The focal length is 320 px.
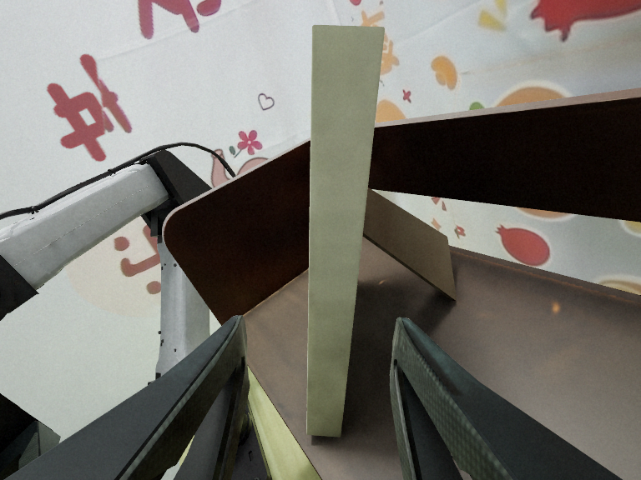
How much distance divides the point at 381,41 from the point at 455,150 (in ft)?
0.49

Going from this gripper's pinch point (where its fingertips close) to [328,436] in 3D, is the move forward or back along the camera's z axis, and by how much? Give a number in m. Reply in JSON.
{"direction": "forward", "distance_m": 0.080}

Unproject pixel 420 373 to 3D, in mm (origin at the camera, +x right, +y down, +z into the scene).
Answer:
(23, 30, 72)

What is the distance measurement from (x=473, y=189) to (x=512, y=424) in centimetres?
19.5

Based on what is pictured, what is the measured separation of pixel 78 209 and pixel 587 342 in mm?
427

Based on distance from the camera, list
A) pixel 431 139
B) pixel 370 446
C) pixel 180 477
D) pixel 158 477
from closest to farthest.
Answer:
pixel 158 477, pixel 180 477, pixel 370 446, pixel 431 139

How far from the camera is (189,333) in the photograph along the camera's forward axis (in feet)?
1.35

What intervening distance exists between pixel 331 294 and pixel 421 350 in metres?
0.06

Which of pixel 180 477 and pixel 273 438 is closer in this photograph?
pixel 180 477

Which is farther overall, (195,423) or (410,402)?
(410,402)

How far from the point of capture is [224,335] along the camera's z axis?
3.32 inches

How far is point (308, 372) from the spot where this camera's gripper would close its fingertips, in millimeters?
65

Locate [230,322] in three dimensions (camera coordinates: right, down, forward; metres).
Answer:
(-0.026, 0.024, 0.093)

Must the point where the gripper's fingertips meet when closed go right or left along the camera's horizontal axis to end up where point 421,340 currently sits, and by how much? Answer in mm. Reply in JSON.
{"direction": "right", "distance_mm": 27}

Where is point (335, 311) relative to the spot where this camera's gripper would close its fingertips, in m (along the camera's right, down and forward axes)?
(0.007, 0.000, 0.034)

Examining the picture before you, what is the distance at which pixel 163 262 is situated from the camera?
0.44 meters

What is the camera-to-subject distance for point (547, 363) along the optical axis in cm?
17.3

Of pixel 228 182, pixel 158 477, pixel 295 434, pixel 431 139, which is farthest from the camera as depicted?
pixel 228 182

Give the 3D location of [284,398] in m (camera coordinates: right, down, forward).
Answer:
(-0.025, 0.108, 0.216)

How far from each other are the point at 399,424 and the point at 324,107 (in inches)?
3.63

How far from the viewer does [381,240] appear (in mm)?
183

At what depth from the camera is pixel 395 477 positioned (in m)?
0.15

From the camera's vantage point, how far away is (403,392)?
0.296 feet

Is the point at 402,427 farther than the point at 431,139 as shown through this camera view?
No

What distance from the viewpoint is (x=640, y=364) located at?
0.515ft

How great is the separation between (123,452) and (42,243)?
32.9cm

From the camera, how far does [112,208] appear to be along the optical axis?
0.35 meters
